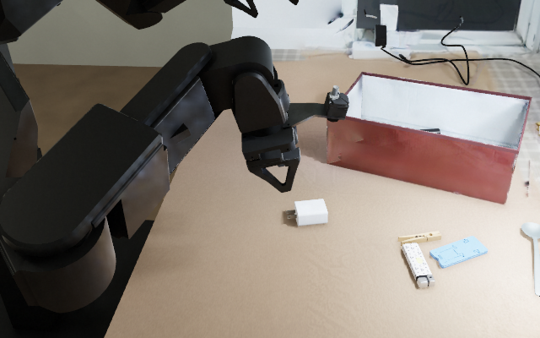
What depth would a depth sensor at the camera report for pixel (396, 165)?
104.3 cm

The wooden clothes peg at (429, 236): more than 40 cm from the lens or not?
Yes

depth of the white patterned lighter at (415, 264)
86.8 cm

How far off is pixel (20, 3) from whoever took this picture?
84.9 cm

camera to the blue rectangular block at (461, 252) distance pls
89.5 cm

